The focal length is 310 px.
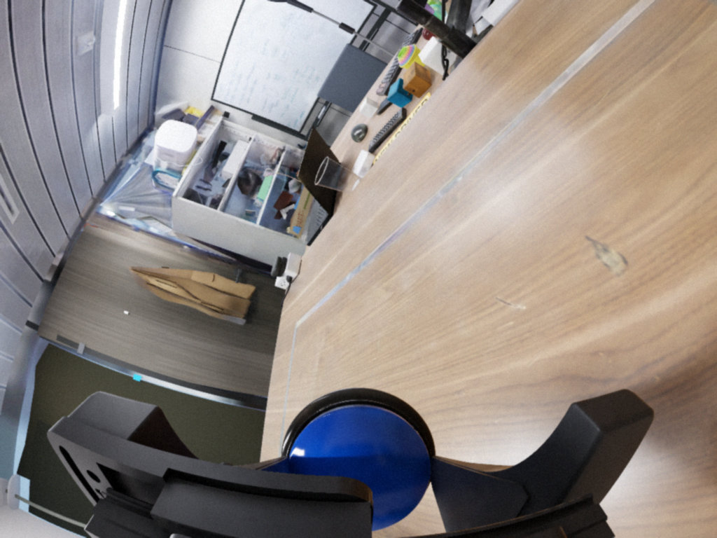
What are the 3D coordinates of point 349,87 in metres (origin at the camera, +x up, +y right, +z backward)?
(1.131, -0.059, -1.707)

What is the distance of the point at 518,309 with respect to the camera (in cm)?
24.8

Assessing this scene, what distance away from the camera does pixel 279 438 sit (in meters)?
0.710

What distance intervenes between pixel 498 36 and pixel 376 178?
15.27 inches

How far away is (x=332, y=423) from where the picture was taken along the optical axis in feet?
0.450

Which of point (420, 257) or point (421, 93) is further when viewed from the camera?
point (421, 93)

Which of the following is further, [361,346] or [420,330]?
[361,346]

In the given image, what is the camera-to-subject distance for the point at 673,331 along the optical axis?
4.72 inches

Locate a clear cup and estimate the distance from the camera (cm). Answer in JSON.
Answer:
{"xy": [343, 176], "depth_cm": 87.0}

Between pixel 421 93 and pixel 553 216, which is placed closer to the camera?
pixel 553 216

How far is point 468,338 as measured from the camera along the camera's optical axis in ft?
0.962

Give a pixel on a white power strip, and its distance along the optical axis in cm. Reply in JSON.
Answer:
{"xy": [293, 270], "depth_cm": 100.4}

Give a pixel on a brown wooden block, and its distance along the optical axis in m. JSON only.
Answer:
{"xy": [416, 84], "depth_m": 0.675}

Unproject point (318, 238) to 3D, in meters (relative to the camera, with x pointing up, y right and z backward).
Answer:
(0.092, -0.119, -0.926)

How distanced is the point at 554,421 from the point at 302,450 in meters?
0.181

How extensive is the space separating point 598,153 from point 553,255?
4.08 inches

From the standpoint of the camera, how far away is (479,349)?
27.4 cm

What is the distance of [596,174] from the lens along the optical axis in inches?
7.97

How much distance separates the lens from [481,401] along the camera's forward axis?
0.250 meters

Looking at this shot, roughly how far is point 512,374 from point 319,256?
683 mm
